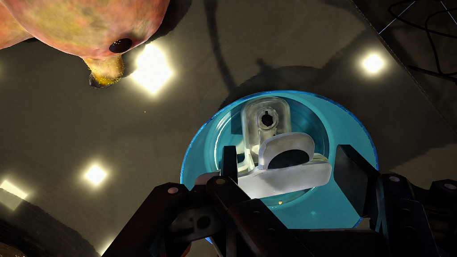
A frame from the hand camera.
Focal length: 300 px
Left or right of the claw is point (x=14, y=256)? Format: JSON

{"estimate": "left"}

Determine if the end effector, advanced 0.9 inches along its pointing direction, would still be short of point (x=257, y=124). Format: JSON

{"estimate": true}

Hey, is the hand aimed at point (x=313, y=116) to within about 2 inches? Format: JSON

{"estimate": true}

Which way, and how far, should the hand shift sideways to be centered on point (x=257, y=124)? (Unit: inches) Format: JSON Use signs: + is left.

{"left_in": 0.5}

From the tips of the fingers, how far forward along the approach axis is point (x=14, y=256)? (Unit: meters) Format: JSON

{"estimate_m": 0.035}

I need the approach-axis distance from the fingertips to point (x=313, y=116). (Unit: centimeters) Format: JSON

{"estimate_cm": 4.8}

